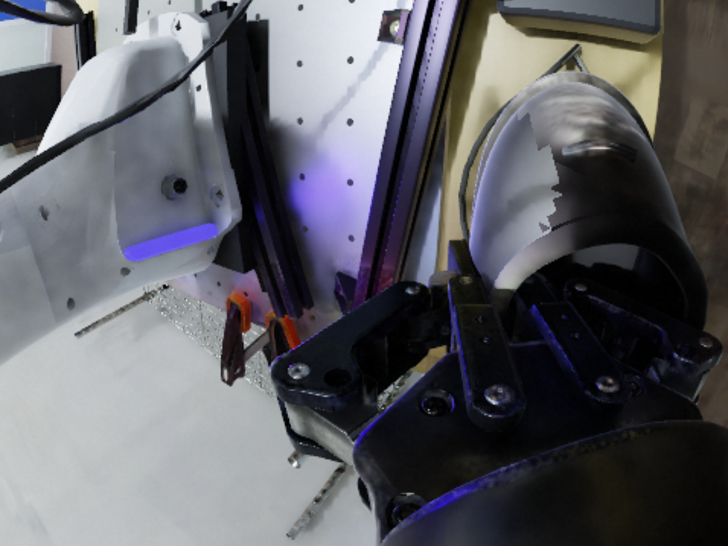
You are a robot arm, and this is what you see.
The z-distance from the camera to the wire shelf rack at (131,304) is 1147 mm.
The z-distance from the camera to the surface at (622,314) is 98 mm.
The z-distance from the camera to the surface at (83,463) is 711 mm.
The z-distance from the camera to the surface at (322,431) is 84 mm.
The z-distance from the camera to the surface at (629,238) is 71 mm.
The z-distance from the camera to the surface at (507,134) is 125 mm.
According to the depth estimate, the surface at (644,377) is 75 mm from the camera.
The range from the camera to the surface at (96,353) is 1015 mm.
